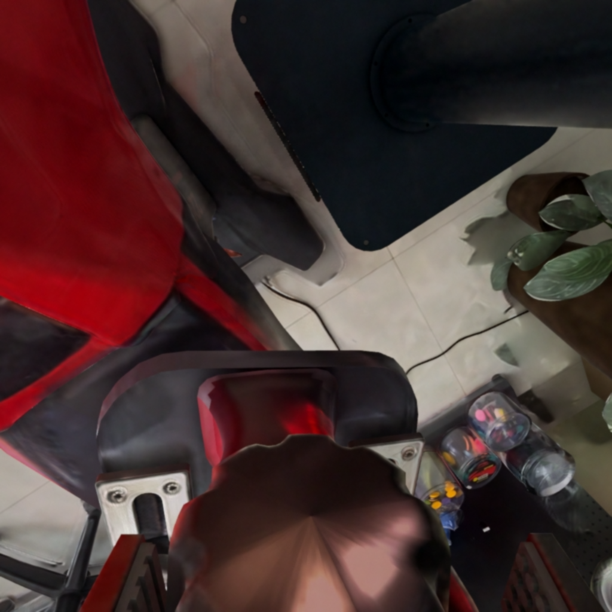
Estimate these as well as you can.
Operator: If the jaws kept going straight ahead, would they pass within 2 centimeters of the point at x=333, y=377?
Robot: no
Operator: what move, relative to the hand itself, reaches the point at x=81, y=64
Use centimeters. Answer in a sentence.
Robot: Reaching the point at x=81, y=64 means the fingers travel 13.1 centimeters left, 11.8 centimeters up and 19.6 centimeters forward.
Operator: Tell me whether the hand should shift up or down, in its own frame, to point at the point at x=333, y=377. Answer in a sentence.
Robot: In gripper coordinates, pointing straight at the point at x=333, y=377 requires the gripper to move down.
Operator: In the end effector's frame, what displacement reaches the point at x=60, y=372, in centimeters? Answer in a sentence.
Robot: Using the gripper's own axes, the move from the fingertips to the point at x=60, y=372 is 15.3 centimeters left, 4.7 centimeters down and 13.9 centimeters forward.
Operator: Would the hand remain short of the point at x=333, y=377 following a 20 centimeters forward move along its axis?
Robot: no
